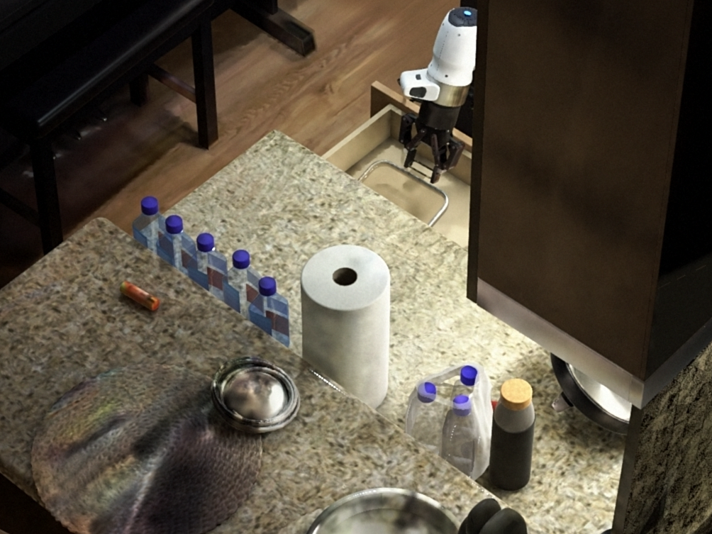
### What's the distance from my viewpoint to the surface at x=284, y=227? [feet] Use a full sentence.
The camera is separated from the surface at x=284, y=227 by 13.7 ft.

### What's the distance from my viewpoint to the surface at x=139, y=103? [feet] Use a full sentence.
The camera is separated from the surface at x=139, y=103 by 18.5 ft.

### What's the distance from my viewpoint to the black bottle at pixel x=507, y=436? [feet] Use a full sentence.
The camera is separated from the black bottle at pixel x=507, y=436 by 12.0 ft.

